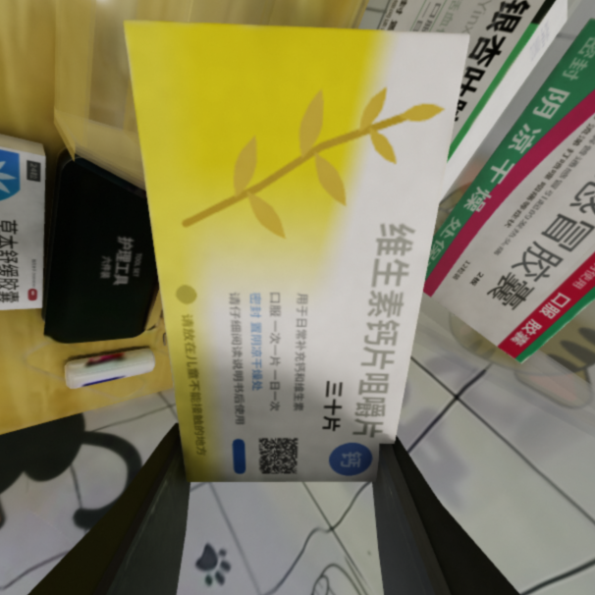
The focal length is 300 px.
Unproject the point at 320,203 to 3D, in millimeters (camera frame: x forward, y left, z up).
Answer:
(64, -5, 20)

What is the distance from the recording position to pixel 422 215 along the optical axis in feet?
0.213

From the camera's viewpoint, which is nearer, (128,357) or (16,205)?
(16,205)

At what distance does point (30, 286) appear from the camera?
235mm

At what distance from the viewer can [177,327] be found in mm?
73

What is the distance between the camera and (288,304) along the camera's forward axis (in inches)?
2.84

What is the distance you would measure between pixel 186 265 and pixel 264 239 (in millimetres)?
19

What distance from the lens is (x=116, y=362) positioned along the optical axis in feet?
1.112

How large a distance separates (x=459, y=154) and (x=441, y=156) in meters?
0.088

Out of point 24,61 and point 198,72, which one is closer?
point 198,72

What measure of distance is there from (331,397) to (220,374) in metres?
0.030

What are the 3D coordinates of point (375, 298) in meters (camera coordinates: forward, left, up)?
(0.072, -0.019, 0.000)

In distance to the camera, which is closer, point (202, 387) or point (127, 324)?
point (202, 387)

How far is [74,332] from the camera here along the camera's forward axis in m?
0.274

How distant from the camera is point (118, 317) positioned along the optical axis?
291 mm

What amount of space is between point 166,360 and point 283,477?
37.4cm

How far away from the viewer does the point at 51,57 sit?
18.1 cm

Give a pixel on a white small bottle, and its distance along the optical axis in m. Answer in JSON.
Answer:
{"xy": [95, 371], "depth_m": 0.324}
